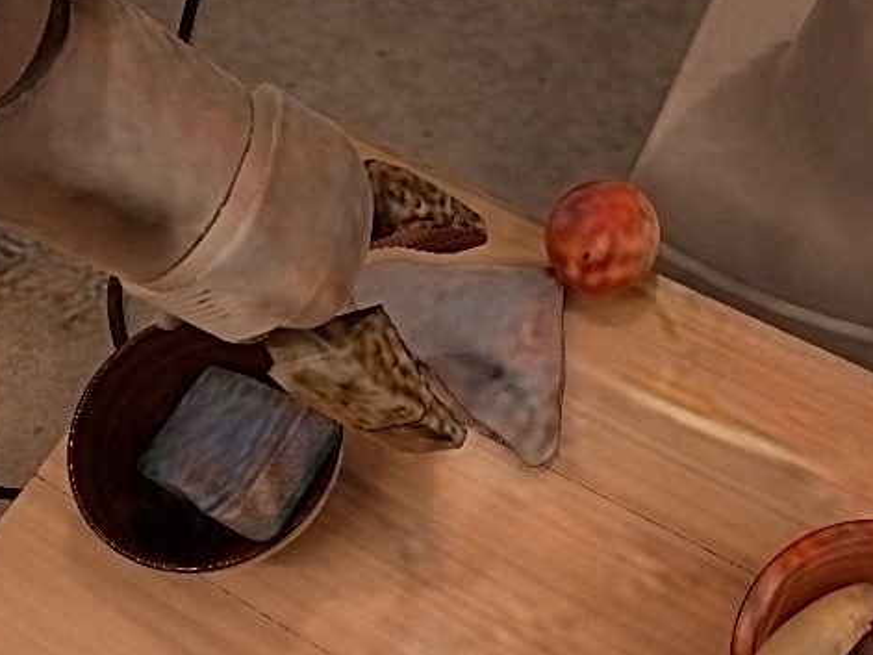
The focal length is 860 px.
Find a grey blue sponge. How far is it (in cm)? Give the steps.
Position in the image: (236, 448)
Endpoints: (201, 510), (276, 388)
Size in pixels = √((276 - 201)² + (510 - 388)²) = 143 px
Real size ≈ 6.9 cm
Depth = focal length × real size / size in pixels = 860 × 6.9 / 143 = 41.5 cm
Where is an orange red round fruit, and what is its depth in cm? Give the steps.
Position in the image: (594, 236)
Endpoints: (544, 237), (659, 237)
Size in pixels = 659 - 544 = 115 px
Real size ≈ 6.9 cm
Depth = focal length × real size / size in pixels = 860 × 6.9 / 115 = 51.6 cm
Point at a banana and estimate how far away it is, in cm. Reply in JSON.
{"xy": [844, 620], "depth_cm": 42.5}
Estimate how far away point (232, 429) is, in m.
0.45
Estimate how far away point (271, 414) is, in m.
0.43
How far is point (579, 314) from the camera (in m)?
0.56
